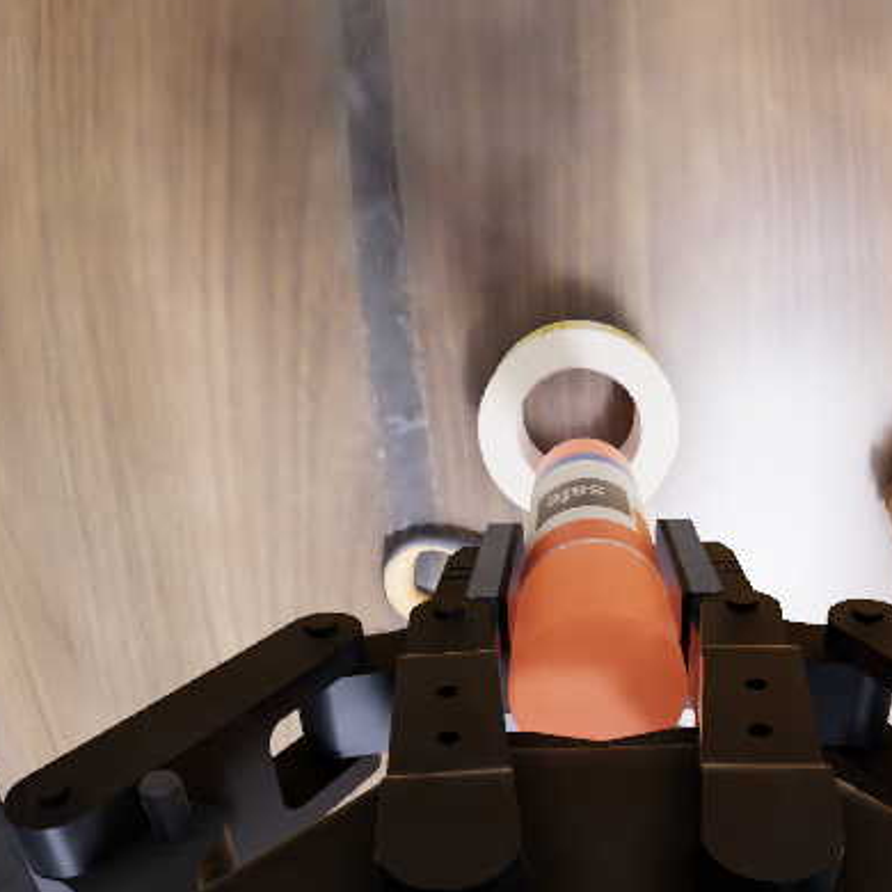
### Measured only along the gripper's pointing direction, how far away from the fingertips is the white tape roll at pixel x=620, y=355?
~9.9 cm

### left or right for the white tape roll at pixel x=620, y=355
right

